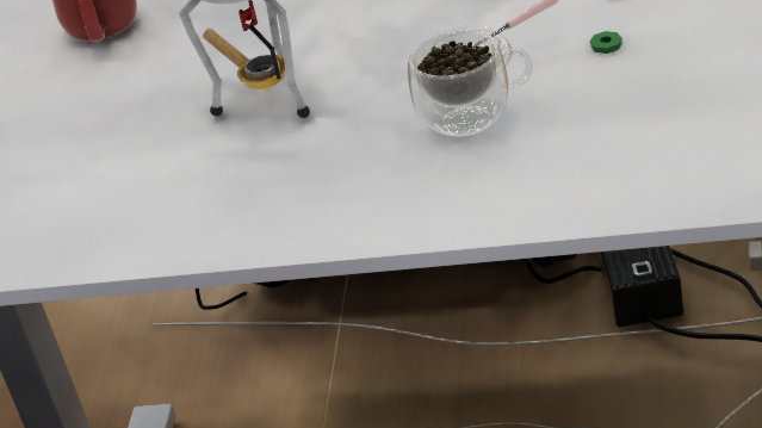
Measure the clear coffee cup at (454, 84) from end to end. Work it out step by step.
Real span ~ 10.7 cm
Edge pixels: (425, 122), (492, 37)
Span in the image = sqrt((492 - 425)**2 + (122 - 37)**2) = 108 px
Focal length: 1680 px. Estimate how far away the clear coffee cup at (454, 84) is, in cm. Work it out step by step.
Distance from the camera = focal length * real span / span in the image = 1680 * 10.7 / 108 = 166.4 cm
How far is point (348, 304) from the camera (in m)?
2.661
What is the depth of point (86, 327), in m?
2.718
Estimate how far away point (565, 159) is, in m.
1.611
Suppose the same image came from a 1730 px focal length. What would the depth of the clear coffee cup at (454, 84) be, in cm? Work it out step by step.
Distance from the camera = focal length * real span / span in the image = 1730 * 10.7 / 108 = 171.4 cm
